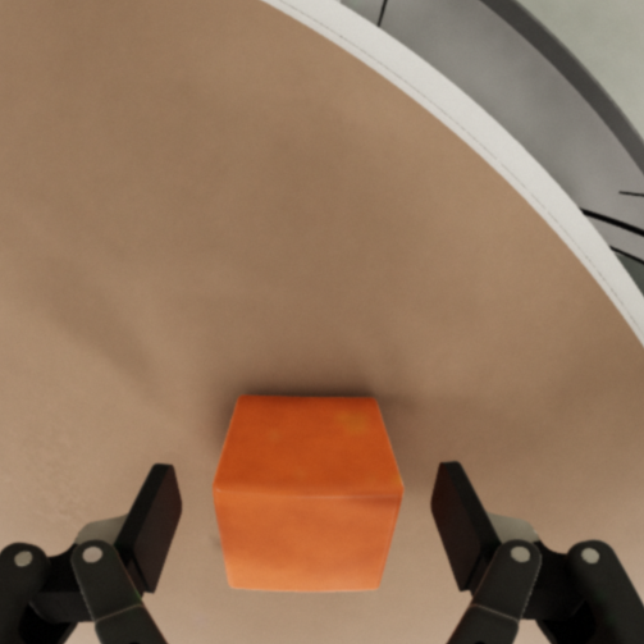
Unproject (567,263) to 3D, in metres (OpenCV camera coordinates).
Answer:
(0.093, -0.021, 0.127)

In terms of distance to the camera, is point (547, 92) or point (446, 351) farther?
point (547, 92)

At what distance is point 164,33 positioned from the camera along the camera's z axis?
97 mm

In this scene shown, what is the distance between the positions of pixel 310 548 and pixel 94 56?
17.1 cm

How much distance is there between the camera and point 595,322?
0.136 meters

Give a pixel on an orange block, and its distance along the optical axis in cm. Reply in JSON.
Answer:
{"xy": [324, 508], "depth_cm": 9.4}

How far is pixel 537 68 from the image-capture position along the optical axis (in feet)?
2.424

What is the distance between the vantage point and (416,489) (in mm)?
157

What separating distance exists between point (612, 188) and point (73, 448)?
122.4 cm

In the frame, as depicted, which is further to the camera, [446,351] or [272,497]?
[446,351]

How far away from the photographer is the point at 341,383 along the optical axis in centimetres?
13.8

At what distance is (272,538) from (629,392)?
0.172 meters

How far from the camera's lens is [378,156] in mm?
114

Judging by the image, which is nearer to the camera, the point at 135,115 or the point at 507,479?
the point at 135,115

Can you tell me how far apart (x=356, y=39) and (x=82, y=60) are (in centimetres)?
9.4

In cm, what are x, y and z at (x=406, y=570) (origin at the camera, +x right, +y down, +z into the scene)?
(4.6, 13.1, 17.7)

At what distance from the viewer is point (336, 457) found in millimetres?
105

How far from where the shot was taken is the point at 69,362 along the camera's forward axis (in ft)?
0.433
